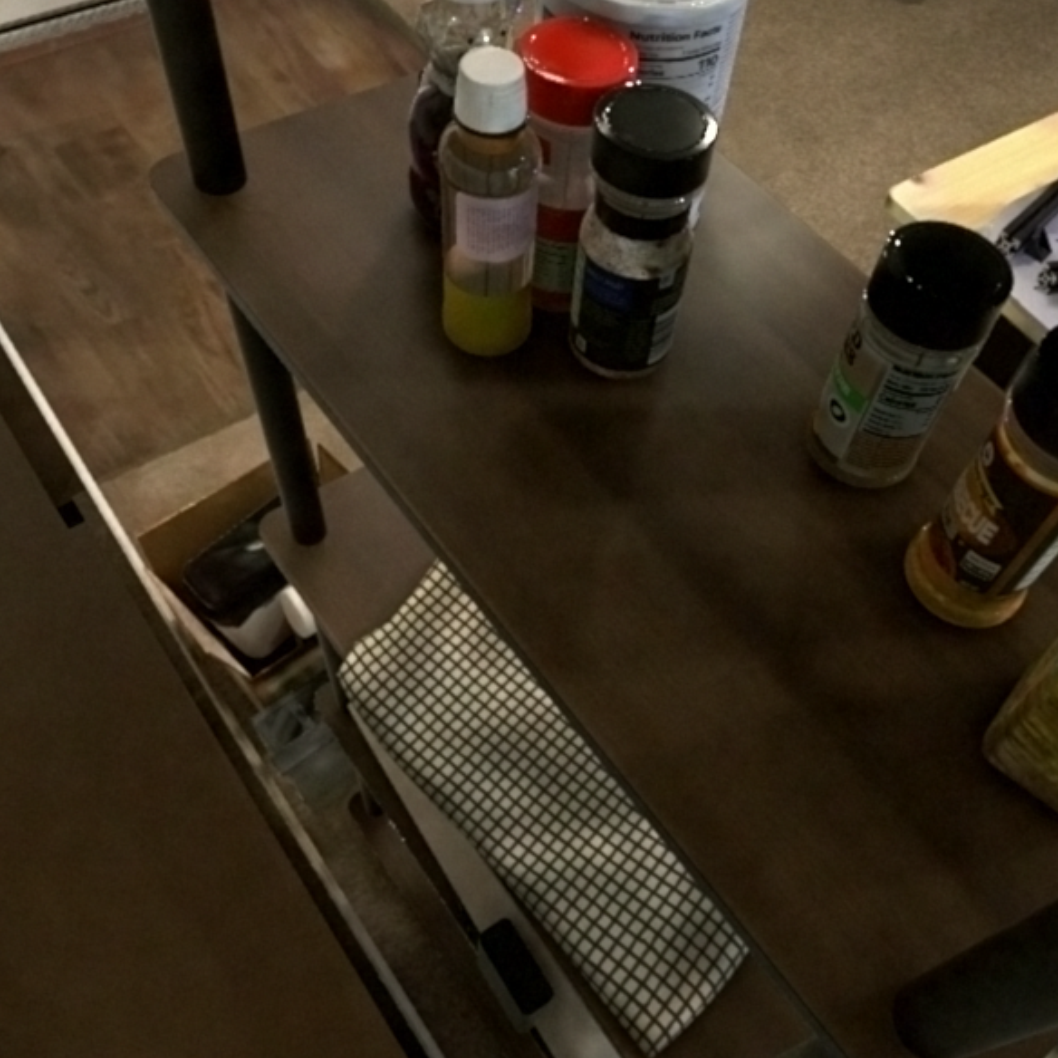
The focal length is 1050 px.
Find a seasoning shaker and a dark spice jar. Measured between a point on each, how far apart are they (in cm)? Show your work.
Seasoning shaker: at (872, 433), depth: about 47.3 cm
Dark spice jar: at (634, 250), depth: about 45.9 cm
Gap across the image: about 13.3 cm
Depth gap = 47.3 - 45.9 = 1.4 cm
Straight-line distance = sqrt(gap across the image^2 + depth gap^2) = sqrt(13.3^2 + 1.4^2) = 13.4 cm
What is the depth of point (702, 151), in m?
0.422
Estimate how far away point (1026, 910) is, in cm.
40.1
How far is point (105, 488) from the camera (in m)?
1.749
